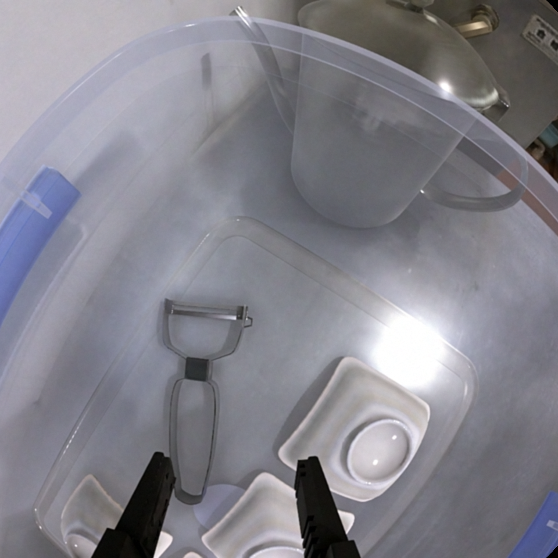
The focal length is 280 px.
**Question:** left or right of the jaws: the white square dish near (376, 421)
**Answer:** right

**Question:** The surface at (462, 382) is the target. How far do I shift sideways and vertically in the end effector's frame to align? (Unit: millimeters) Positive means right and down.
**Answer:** [+166, +23]

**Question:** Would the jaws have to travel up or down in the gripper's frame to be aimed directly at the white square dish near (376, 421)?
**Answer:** down

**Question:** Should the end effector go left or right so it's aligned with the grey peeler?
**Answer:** left

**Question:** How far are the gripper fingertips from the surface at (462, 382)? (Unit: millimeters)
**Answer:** 185

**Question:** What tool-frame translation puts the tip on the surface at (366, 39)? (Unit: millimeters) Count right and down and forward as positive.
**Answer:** [+50, -160, +17]

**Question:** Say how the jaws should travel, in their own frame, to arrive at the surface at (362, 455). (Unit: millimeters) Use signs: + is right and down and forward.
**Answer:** [+64, +30, +32]

